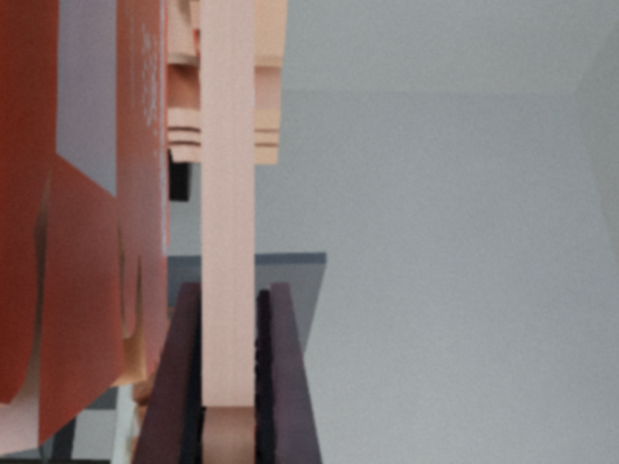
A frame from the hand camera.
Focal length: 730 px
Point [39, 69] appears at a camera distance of 18 cm.
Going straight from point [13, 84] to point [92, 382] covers 12 cm.
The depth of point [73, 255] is 22 cm.
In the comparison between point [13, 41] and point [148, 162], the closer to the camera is point [13, 41].
